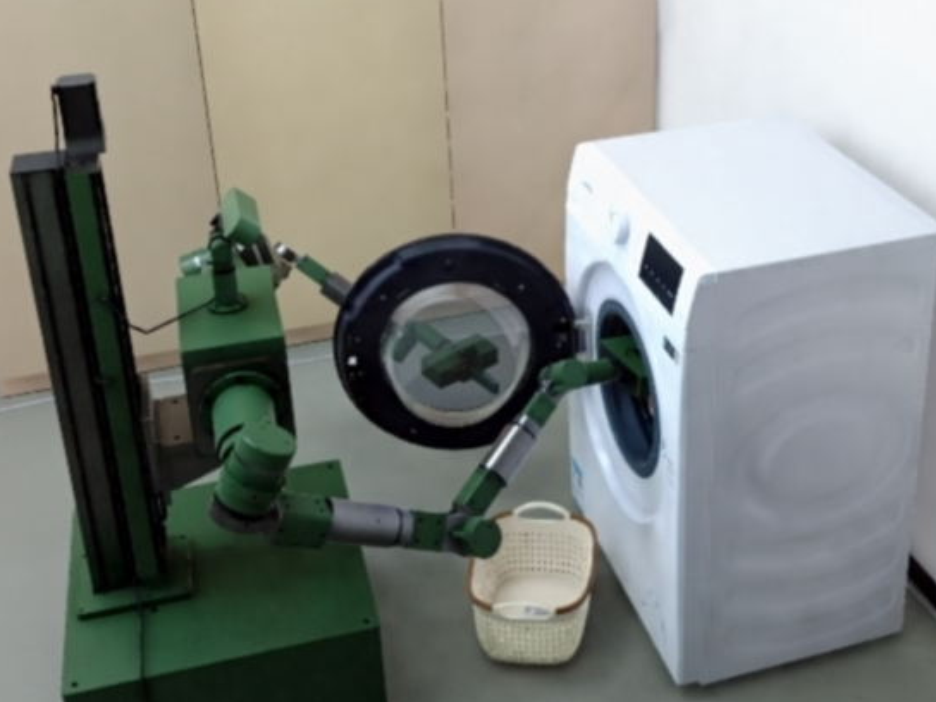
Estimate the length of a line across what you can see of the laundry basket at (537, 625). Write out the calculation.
Actual size ≈ 31.9 cm
Opposite edges: (512, 662), (545, 502)
Apparent size = √((545 - 512)² + (662 - 502)²) = 163 px
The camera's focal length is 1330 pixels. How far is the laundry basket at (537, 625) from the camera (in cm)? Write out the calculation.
Distance = focal length · actual size / apparent size = 1330 · 31.9 / 163 = 260.3 cm
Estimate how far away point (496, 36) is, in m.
3.426
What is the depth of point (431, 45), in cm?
337.6
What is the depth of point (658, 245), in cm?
220.0
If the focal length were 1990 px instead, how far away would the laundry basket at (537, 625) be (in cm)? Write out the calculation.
Distance = focal length · actual size / apparent size = 1990 · 31.9 / 163 = 389.5 cm
